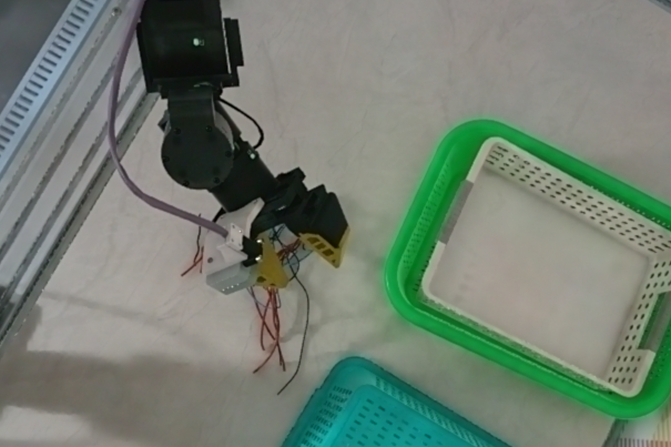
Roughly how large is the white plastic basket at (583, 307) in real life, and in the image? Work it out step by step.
Actual size ≈ 30.2 cm
Edges: (447, 213), (668, 323)
Apparent size = sqrt((668 - 447)^2 + (323 - 213)^2) = 247 px
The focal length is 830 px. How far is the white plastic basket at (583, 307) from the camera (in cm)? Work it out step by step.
Distance from the camera = focal length * actual size / apparent size = 830 * 30.2 / 247 = 101.5 cm
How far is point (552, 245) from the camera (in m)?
1.058
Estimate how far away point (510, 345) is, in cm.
102.1
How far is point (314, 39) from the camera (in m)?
1.063
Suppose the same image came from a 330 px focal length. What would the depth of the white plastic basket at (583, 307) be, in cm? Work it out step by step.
Distance from the camera = focal length * actual size / apparent size = 330 * 30.2 / 247 = 40.3 cm
